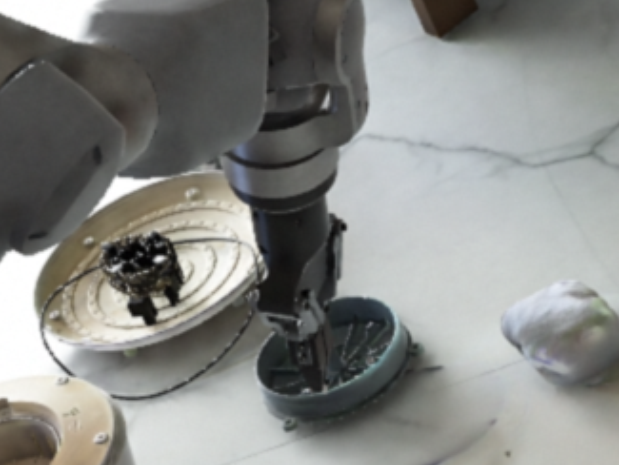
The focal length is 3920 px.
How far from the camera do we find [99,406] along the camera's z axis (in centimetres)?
262.6

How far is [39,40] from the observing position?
208.4 centimetres

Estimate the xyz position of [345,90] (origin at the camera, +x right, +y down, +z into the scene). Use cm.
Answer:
(2.2, -8.6, 239.4)

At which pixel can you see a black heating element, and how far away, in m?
[160, 265], 2.833 m

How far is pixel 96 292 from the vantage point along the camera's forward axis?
9.550 ft

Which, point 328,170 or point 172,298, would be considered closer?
point 328,170

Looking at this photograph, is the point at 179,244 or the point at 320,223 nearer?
the point at 320,223

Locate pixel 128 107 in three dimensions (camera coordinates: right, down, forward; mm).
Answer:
(-98, -68, 2134)

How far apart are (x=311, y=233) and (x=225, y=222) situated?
1.458 feet

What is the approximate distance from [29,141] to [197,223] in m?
0.906

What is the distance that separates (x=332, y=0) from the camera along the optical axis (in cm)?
237.0

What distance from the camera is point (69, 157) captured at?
203.0 cm

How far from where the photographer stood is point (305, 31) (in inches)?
93.07

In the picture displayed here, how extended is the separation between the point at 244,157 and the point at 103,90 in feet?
1.030

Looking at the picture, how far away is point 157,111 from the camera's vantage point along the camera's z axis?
216.3 centimetres

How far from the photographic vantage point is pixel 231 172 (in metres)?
2.444

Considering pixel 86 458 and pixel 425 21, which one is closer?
pixel 86 458

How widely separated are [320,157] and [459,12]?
61.7 centimetres
